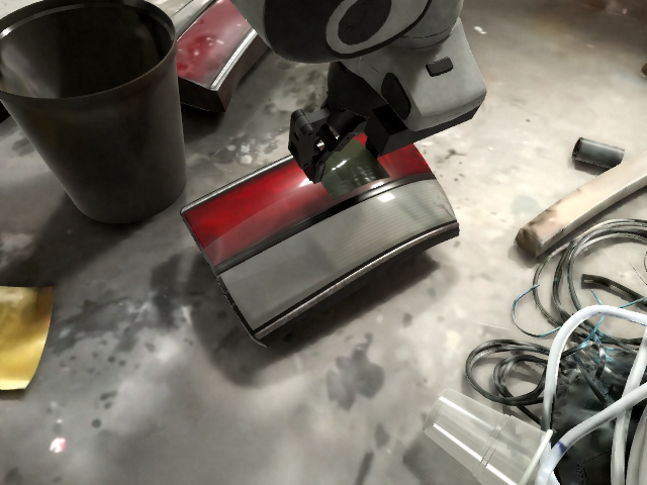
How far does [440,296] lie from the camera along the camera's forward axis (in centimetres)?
60.2

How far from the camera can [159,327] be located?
566 mm

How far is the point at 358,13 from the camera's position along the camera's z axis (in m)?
0.26

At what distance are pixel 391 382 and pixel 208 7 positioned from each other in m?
0.65

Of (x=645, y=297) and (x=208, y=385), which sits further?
(x=645, y=297)

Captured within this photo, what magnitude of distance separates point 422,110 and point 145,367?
0.39 metres

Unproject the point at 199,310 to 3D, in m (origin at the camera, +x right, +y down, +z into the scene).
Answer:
(-0.141, 0.078, 0.581)

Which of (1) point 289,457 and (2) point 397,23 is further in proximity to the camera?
(1) point 289,457

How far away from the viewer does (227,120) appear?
78.7 cm

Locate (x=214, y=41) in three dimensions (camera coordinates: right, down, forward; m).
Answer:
(-0.161, -0.298, 0.758)

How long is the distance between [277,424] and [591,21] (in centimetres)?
98.0

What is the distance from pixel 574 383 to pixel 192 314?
414 millimetres

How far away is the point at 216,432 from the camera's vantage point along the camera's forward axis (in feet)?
1.63

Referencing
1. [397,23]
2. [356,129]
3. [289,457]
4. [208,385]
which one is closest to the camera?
[397,23]

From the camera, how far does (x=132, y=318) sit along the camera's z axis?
0.57m

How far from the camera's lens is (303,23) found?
0.25 m

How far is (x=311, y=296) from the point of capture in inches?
20.98
